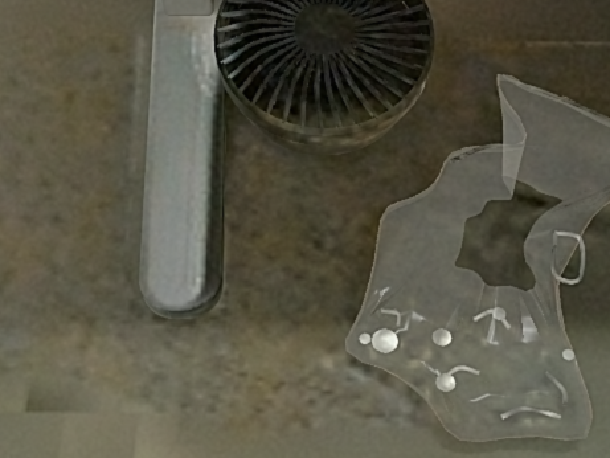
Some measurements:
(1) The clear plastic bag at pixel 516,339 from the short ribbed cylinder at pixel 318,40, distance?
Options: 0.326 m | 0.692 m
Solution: 0.326 m
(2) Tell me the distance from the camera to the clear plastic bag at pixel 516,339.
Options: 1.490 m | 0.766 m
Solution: 0.766 m
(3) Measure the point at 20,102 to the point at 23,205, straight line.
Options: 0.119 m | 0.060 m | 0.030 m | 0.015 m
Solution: 0.119 m
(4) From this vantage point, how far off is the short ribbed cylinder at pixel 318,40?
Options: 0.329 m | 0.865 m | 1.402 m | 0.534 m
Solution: 0.865 m
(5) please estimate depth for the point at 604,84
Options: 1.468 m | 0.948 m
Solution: 0.948 m
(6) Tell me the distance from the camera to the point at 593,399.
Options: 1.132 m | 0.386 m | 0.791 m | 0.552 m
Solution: 0.791 m
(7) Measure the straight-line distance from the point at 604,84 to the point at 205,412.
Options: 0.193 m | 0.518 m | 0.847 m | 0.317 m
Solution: 0.518 m
